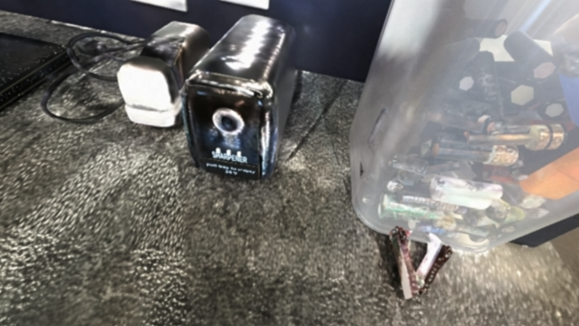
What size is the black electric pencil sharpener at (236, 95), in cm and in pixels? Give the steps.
Actual size ≈ 17.4 cm
Opposite edges: (219, 174), (254, 14)
Apparent size = √((254 − 219)² + (174 − 14)²) = 164 px
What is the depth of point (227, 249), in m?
0.20
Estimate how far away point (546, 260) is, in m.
0.24
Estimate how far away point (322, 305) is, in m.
0.18
